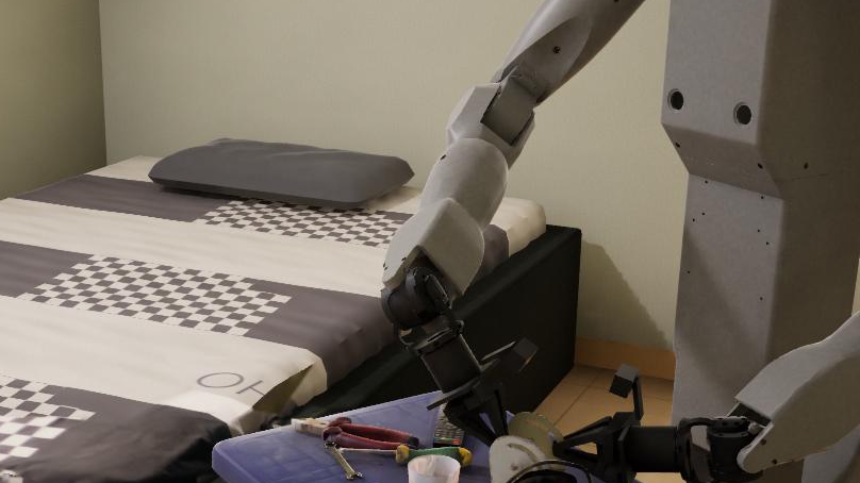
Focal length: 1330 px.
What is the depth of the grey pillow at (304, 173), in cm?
388.9
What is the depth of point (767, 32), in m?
1.607
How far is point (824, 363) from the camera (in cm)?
154.2
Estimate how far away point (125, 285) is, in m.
3.031
